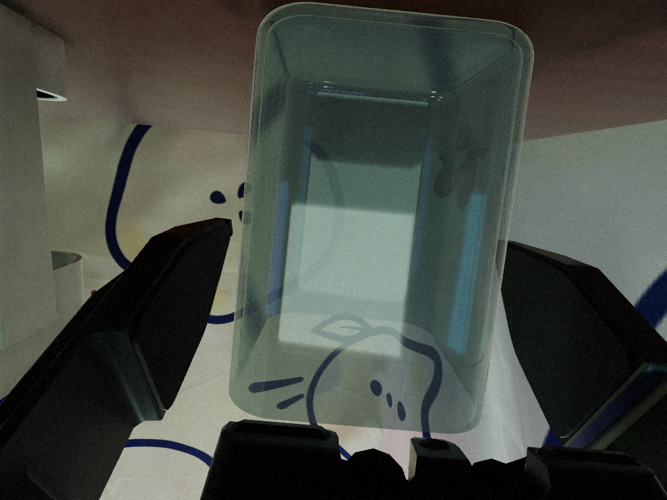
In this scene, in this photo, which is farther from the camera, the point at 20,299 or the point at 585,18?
the point at 20,299

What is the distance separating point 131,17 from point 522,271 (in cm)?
12.6

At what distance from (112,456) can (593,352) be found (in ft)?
0.297

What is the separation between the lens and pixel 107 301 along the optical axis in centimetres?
6.0

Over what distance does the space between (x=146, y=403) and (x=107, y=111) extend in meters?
0.313

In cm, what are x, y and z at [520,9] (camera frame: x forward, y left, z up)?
(7.4, -4.0, 5.1)

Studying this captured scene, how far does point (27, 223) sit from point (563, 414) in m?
0.151

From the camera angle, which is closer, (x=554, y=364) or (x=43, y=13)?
(x=554, y=364)

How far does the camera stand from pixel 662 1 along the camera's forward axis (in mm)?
67

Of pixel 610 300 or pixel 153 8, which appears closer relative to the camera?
pixel 610 300

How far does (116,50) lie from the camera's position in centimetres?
12.8

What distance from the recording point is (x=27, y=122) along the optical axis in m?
0.105

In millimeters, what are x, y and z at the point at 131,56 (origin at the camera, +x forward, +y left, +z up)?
(134, 77, 74)

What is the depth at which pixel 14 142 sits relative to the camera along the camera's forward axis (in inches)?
3.95

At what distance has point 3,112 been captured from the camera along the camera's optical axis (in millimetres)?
96

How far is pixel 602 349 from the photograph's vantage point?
0.208ft

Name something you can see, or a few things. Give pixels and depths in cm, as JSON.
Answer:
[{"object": "translucent cup", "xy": [427, 185], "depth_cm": 8.0}]

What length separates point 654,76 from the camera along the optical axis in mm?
105
